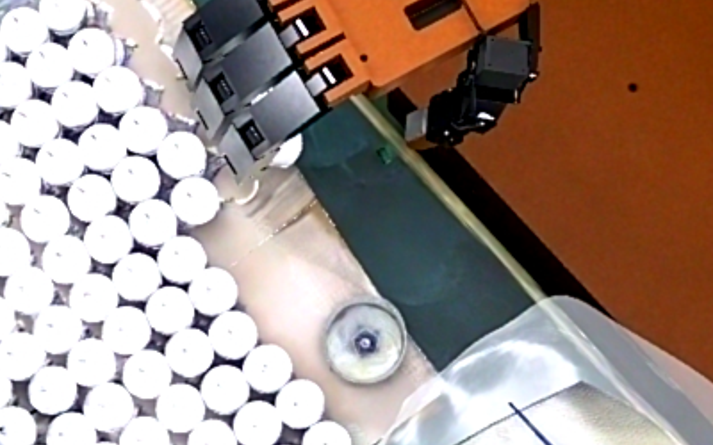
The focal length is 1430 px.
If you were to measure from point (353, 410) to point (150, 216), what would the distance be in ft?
0.69

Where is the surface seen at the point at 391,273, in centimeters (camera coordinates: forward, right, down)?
(110.0, 2.7, 3.9)

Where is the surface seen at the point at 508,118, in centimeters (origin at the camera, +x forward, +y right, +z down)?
(155.3, 16.5, -11.3)

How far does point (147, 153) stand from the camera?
1.09 meters

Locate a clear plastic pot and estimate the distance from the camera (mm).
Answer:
(373,324), 1080 mm

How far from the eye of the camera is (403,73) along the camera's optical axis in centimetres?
94.9

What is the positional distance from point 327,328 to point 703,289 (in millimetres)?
590

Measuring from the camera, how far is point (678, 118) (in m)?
1.55

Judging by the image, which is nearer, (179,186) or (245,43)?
(245,43)

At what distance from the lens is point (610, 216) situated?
60.40 inches

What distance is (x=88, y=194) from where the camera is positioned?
106.1 cm

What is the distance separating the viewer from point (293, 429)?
107.7 cm

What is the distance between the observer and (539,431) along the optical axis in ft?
3.50

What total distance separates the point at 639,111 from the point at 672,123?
39mm

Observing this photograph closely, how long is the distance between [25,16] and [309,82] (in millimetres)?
281

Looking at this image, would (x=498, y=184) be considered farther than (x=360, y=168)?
Yes

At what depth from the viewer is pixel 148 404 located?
1082 millimetres

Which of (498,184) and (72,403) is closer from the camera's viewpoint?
(72,403)
